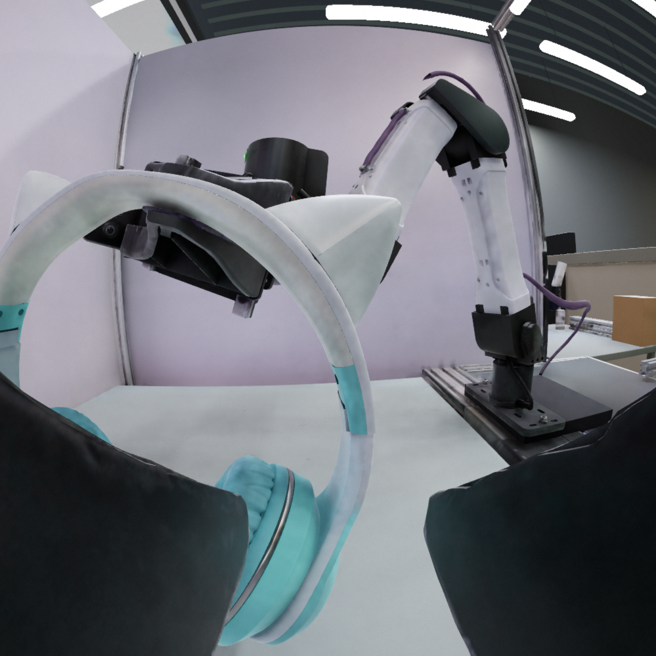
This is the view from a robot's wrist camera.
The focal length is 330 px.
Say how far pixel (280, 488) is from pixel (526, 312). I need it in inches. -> 15.4 inches.
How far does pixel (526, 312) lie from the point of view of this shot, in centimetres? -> 37.3 centimetres.
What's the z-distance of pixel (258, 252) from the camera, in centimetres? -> 9.2 centimetres.
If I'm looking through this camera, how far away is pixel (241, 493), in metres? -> 0.094 metres.
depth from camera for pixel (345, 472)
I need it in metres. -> 0.102 metres.
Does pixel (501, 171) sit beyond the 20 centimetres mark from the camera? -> Yes.
